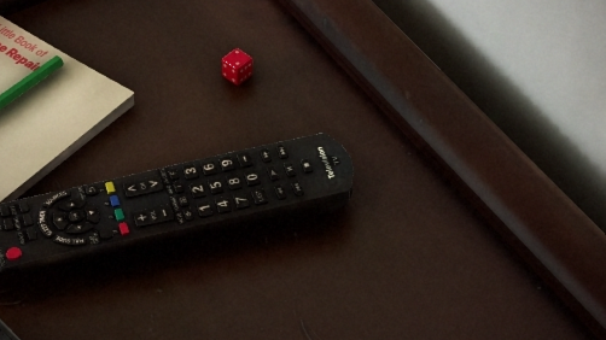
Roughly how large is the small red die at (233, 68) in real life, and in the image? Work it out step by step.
Actual span ~ 2.1 cm
Opposite edges: (223, 76), (250, 56)
Apparent span = sqrt((250 - 223)**2 + (76 - 56)**2) = 34 px
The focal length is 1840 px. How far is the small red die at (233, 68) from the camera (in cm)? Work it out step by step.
Depth = focal length * actual span / apparent span = 1840 * 2.1 / 34 = 113.6 cm
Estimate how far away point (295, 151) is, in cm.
105.4
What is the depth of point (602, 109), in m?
1.027
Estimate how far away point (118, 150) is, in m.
1.095
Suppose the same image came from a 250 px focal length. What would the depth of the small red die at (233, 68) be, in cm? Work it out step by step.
Depth = focal length * actual span / apparent span = 250 * 2.1 / 34 = 15.4 cm
